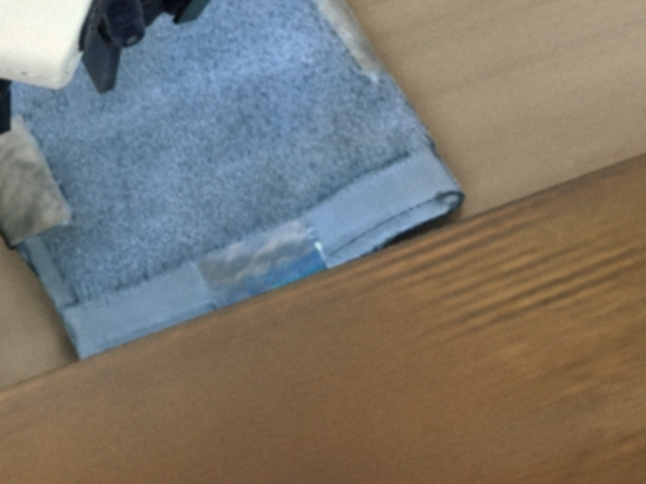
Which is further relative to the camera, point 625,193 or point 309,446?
point 625,193

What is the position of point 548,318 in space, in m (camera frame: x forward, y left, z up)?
(0.577, -0.070, -0.024)

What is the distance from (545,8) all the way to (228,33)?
138 mm

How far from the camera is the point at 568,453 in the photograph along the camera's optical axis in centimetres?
56.3

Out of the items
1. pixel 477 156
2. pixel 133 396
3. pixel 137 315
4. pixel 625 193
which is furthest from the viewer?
pixel 477 156

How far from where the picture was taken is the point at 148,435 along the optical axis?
541 mm

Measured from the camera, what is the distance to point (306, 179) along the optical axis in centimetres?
71.6

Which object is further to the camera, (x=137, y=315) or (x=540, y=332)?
(x=137, y=315)

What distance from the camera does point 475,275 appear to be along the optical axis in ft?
1.895

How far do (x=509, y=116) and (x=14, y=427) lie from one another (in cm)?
29.3

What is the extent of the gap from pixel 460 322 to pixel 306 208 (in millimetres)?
154

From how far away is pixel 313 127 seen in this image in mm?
725

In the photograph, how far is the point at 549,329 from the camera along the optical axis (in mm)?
576

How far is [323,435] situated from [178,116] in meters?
0.205

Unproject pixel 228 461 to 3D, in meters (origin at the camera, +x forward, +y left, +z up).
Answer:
(0.543, 0.028, -0.065)

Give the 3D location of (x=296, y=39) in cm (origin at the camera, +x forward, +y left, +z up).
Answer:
(73.7, 1.1, 8.2)

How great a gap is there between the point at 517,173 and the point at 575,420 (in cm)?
19.3

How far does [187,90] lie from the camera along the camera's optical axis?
0.720 meters

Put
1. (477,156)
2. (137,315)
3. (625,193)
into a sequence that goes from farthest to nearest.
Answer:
(477,156) > (137,315) > (625,193)

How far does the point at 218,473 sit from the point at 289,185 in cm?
19.6

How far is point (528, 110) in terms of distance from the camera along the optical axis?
0.753m

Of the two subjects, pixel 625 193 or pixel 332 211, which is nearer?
pixel 625 193

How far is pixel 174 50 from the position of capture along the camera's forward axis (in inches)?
28.53
